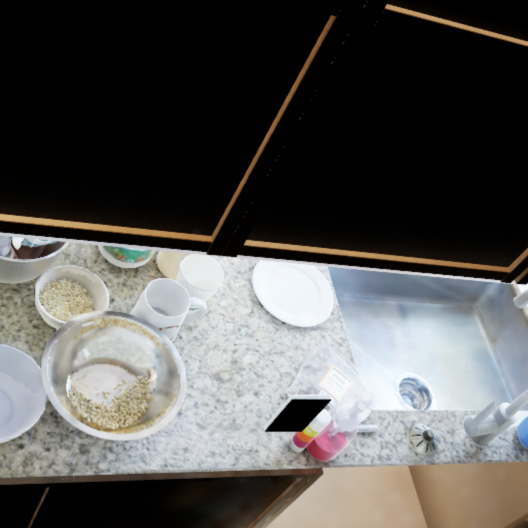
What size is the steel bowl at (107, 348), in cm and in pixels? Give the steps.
Physical size ~ 24.3 cm
Edges: (63, 325), (164, 426)
Apparent size = sqrt((164 - 63)**2 + (426 - 325)**2) = 143 px
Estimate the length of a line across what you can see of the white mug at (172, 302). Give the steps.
Physical size ~ 9.2 cm
Edges: (156, 328), (183, 288)
Apparent size = sqrt((183 - 156)**2 + (328 - 288)**2) = 48 px
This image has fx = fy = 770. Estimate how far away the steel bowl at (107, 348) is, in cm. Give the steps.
Distance = focal length * physical size / apparent size = 770 * 24.3 / 143 = 130.8 cm
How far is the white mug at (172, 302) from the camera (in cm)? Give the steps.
Distance = focal length * physical size / apparent size = 770 * 9.2 / 48 = 147.6 cm
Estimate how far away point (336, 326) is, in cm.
165.3
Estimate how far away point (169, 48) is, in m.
0.623
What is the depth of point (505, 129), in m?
0.783
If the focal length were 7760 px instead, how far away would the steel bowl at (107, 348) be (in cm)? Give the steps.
Distance = focal length * physical size / apparent size = 7760 * 24.3 / 143 = 1318.7 cm
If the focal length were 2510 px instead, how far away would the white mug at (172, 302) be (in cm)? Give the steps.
Distance = focal length * physical size / apparent size = 2510 * 9.2 / 48 = 481.1 cm
